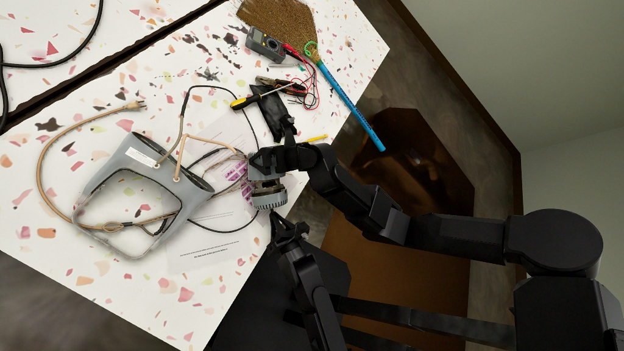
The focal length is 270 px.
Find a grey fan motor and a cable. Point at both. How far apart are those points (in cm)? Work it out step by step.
Grey fan motor: at (262, 191), depth ≈ 69.0 cm
Cable: at (67, 58), depth ≈ 58.6 cm
Offset across the image ≈ 50.5 cm
Depth offset = 69.0 - 58.6 = 10.4 cm
Straight-line distance = sqrt(offset across the image^2 + depth offset^2) = sqrt(50.5^2 + 10.4^2) = 51.6 cm
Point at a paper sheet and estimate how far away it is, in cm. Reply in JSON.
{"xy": [197, 249], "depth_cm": 64.3}
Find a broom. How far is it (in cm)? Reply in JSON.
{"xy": [264, 14], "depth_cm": 94.2}
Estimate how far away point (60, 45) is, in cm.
59.1
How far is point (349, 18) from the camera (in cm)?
126.1
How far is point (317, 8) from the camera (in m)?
1.144
